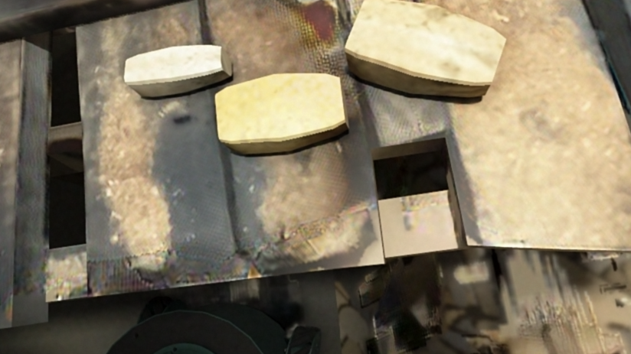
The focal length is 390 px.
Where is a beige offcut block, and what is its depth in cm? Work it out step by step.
Location: (464, 57)
Opposite edges: (352, 27), (495, 72)
Size in pixels = sqrt((495 - 352)^2 + (72 - 27)^2) = 150 px
Physical size: about 8.0 cm
Depth = focal length * physical size / size in pixels = 390 * 8.0 / 150 = 20.8 cm
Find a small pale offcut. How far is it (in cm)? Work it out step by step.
Location: (197, 60)
Opposite edges: (124, 78), (231, 61)
Size in pixels = sqrt((231 - 124)^2 + (78 - 61)^2) = 108 px
Physical size: about 6.5 cm
Depth = focal length * physical size / size in pixels = 390 * 6.5 / 108 = 23.5 cm
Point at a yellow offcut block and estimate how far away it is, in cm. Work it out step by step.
Location: (296, 122)
Opposite edges: (216, 119), (345, 106)
Size in pixels = sqrt((345 - 216)^2 + (119 - 106)^2) = 130 px
Physical size: about 7.3 cm
Depth = focal length * physical size / size in pixels = 390 * 7.3 / 130 = 21.9 cm
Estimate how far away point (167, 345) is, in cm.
88.2
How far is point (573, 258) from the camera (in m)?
0.715
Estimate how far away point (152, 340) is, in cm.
88.9
